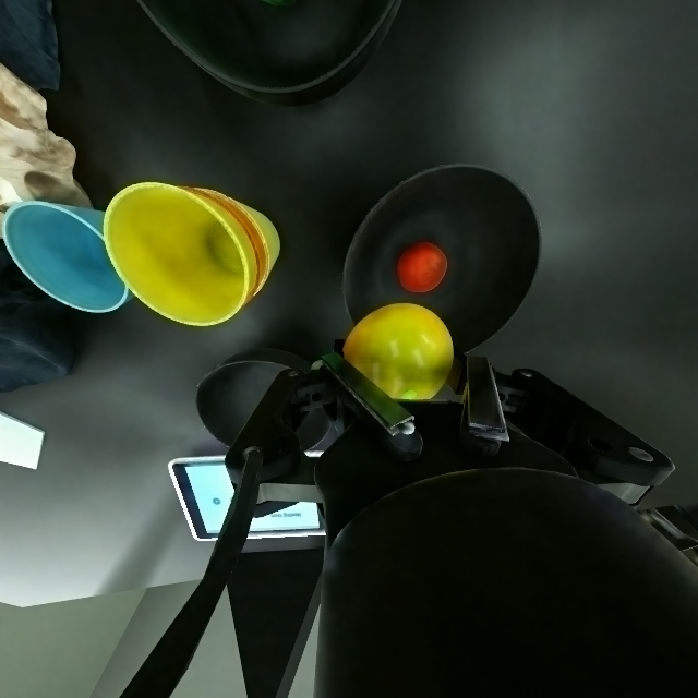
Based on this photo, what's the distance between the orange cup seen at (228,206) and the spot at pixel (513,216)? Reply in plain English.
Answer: In the real scene, the orange cup seen at (228,206) and the spot at pixel (513,216) are separated by 21.8 centimeters, point to point.
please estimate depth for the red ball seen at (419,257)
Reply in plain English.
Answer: From the viewpoint of this photo, the red ball seen at (419,257) is 21.2 centimeters away.
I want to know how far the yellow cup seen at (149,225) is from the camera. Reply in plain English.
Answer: Along the camera's viewing axis, the yellow cup seen at (149,225) is 14.4 centimeters out.
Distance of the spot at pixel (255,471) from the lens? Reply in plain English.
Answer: The range from the camera to the spot at pixel (255,471) is 5.9 centimeters.
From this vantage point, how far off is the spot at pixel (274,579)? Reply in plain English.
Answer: The distance from the camera to the spot at pixel (274,579) is 59.5 centimeters.
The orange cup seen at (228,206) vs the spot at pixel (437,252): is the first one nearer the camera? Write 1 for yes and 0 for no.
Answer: 1
